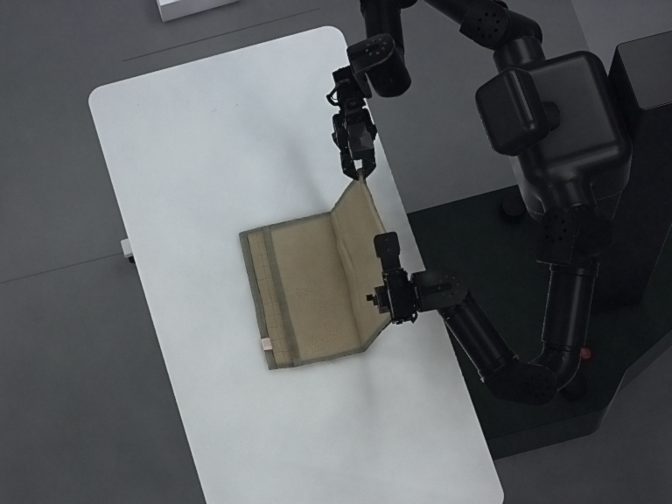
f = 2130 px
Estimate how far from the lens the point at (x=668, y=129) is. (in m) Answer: Around 4.2 metres
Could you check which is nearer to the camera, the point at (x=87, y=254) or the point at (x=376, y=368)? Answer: The point at (x=376, y=368)
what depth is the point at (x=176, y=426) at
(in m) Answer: Around 5.3 metres
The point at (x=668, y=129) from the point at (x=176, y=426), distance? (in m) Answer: Around 1.7 metres
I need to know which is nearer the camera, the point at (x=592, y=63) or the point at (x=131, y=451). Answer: The point at (x=592, y=63)
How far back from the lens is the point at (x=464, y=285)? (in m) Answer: Around 4.1 metres
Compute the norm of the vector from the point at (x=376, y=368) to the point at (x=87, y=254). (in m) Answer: Around 1.2 metres
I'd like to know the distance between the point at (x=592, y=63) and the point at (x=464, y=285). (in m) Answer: Around 0.5 metres
